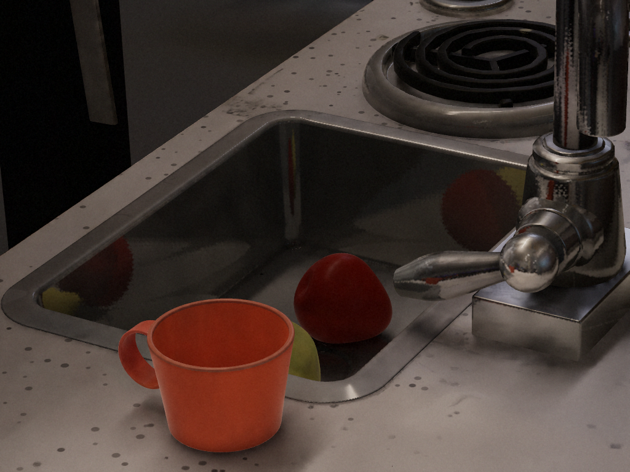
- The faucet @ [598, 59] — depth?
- ~917 mm
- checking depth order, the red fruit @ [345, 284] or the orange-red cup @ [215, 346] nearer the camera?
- the orange-red cup
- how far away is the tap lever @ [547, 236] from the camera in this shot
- ~1012 mm
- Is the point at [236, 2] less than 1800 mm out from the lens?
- no
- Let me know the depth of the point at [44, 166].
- ~1484 mm
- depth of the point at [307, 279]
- ~1163 mm
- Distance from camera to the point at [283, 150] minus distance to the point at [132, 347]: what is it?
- ~252 mm
